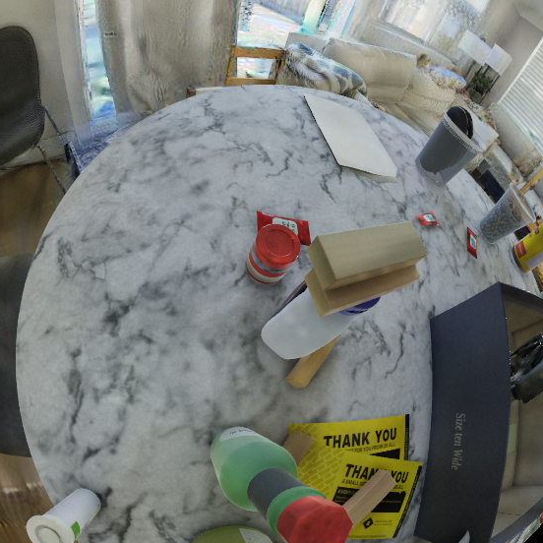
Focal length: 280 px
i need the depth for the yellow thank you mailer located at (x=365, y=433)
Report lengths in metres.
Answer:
0.252
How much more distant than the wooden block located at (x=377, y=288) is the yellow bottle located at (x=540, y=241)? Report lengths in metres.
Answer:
0.285
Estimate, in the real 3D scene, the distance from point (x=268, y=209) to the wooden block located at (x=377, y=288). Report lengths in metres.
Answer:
0.223
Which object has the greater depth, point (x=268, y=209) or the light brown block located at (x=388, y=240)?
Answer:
point (x=268, y=209)
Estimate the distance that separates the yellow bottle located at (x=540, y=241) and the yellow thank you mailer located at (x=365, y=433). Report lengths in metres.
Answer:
0.606
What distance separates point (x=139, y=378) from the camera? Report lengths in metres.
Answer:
0.219
